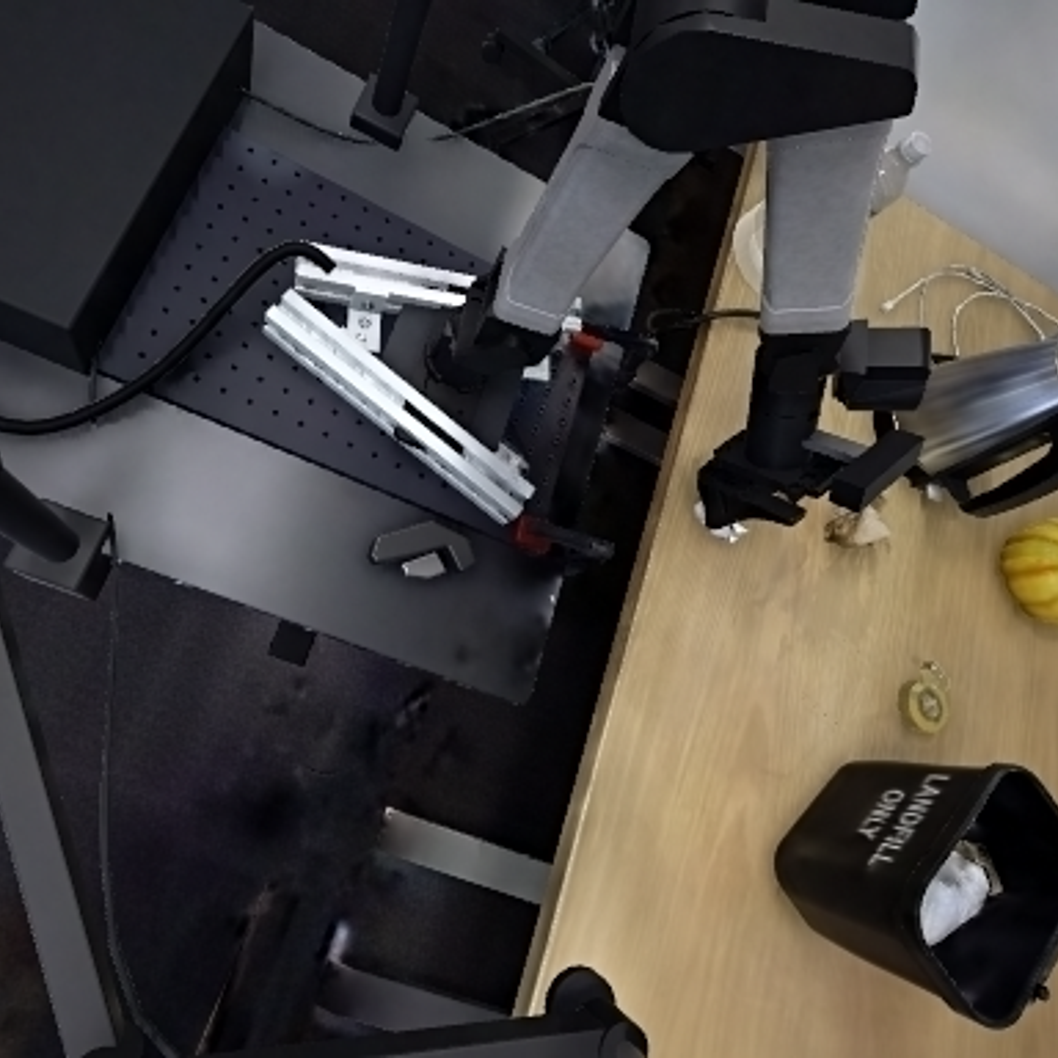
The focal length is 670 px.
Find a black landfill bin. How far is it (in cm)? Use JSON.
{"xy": [894, 844], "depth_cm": 56.2}
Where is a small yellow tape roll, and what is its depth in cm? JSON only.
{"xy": [932, 681], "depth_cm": 76.4}
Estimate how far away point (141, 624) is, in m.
1.245
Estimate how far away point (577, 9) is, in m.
1.753
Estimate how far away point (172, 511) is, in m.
0.596
